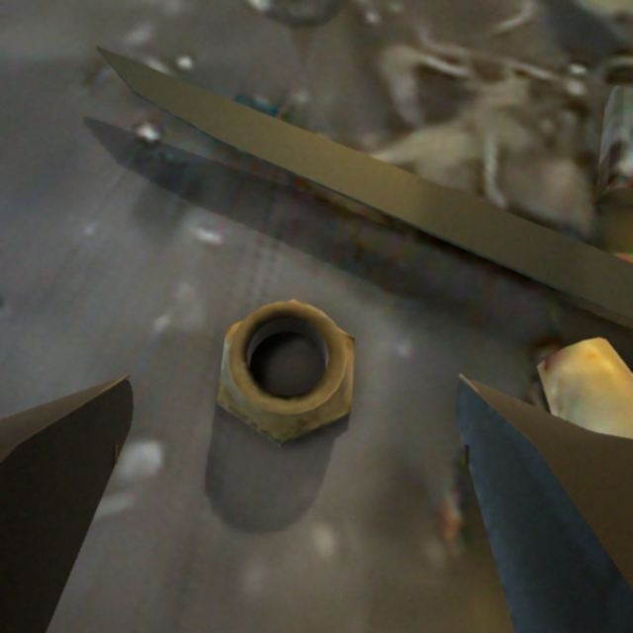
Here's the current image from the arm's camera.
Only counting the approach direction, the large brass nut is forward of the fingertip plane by 1.3 cm.
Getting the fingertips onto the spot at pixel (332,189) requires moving 0.7 cm right, 2.4 cm up and 4.4 cm forward.
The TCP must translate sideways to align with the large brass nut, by 0.1 cm left.
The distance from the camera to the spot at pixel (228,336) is 11.9 cm.
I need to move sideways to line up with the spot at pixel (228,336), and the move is 1.3 cm left.
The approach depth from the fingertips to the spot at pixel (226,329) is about 3.0 cm.
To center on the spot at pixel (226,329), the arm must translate left.
